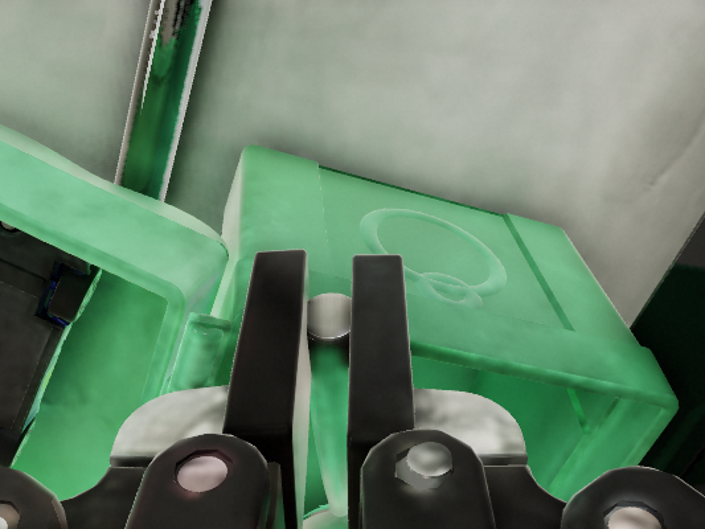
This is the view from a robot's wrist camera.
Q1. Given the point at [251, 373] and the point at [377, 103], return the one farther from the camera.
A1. The point at [377, 103].

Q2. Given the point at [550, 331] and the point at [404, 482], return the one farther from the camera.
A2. The point at [550, 331].

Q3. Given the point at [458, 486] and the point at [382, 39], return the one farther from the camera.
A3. The point at [382, 39].

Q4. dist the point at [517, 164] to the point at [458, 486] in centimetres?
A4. 11.9 centimetres.

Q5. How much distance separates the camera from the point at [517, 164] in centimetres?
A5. 18.6 centimetres.

